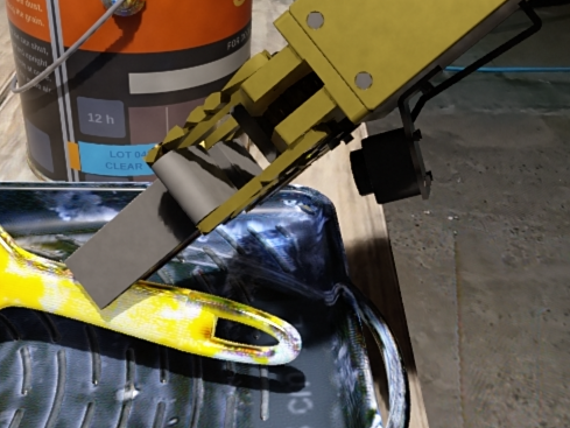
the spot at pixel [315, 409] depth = 283 mm.
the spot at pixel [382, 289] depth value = 398 mm.
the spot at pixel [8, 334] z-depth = 319 mm.
